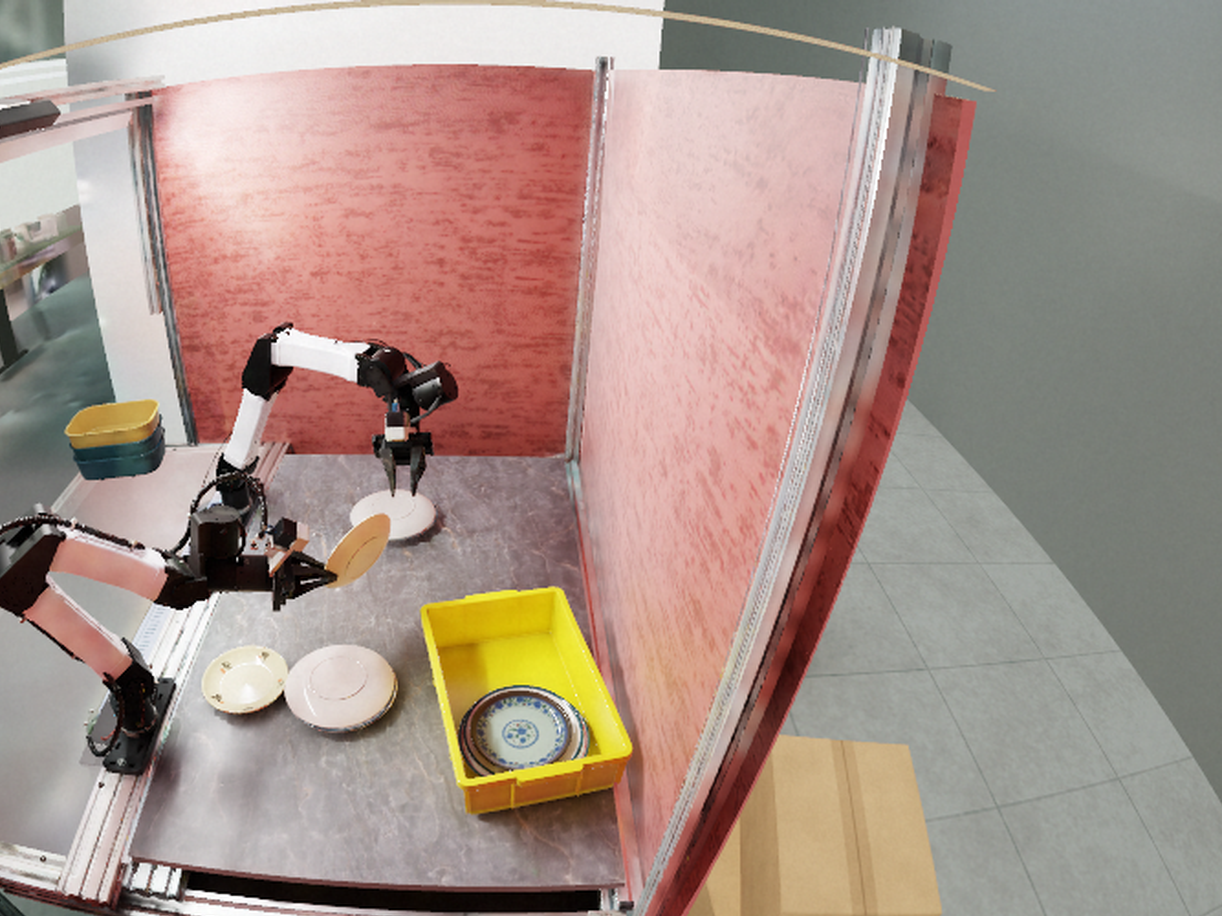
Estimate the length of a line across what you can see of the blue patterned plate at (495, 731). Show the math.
True size: about 15.2 cm
Opposite edges: (469, 730), (571, 730)
Size in pixels = 571 - 469 = 102 px
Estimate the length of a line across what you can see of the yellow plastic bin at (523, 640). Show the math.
True size: about 24.2 cm
Opposite edges: (441, 713), (601, 677)
Size in pixels = sqrt((601 - 441)^2 + (713 - 677)^2) = 164 px
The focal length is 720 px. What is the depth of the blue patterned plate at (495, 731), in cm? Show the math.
Distance = focal length * true size / size in pixels = 720 * 15.2 / 102 = 107.3 cm
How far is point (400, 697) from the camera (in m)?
1.122
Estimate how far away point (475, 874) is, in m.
0.876
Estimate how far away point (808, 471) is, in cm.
41.4
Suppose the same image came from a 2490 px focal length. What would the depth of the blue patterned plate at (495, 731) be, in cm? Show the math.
Distance = focal length * true size / size in pixels = 2490 * 15.2 / 102 = 371.1 cm
